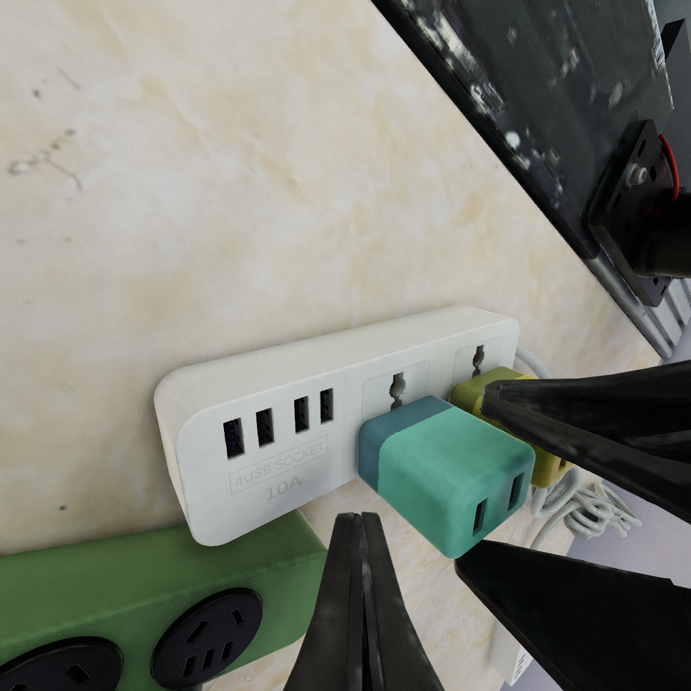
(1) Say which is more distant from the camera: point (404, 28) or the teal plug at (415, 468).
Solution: Point (404, 28).
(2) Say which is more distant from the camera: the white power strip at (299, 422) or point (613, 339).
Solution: Point (613, 339).
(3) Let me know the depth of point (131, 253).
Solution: 10.3 cm.
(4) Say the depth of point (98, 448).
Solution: 11.4 cm.
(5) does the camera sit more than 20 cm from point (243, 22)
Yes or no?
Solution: No.
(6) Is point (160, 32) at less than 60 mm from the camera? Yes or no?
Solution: No.
